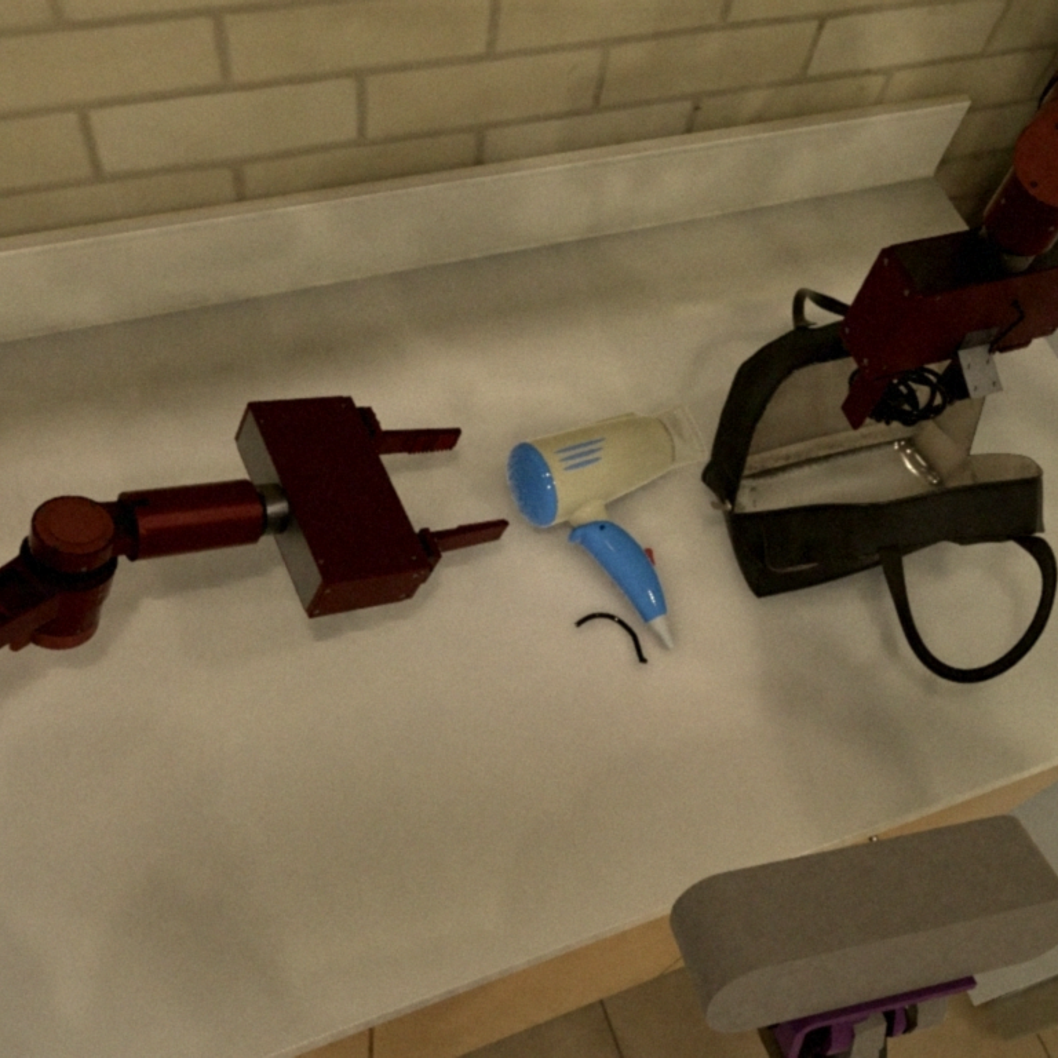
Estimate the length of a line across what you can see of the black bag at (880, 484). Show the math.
Real size ≈ 28.4 cm
Opposite edges: (720, 415), (1056, 560)
Size in the image = √((1056 - 720)² + (560 - 415)²) = 366 px
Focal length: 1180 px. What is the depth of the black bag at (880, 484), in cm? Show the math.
Distance = focal length × real size / size in the image = 1180 × 28.4 / 366 = 91.6 cm
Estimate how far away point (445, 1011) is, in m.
1.08
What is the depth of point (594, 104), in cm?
105.3
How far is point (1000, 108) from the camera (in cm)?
128.0
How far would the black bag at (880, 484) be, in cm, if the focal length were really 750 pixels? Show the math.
Distance = focal length × real size / size in the image = 750 × 28.4 / 366 = 58.2 cm
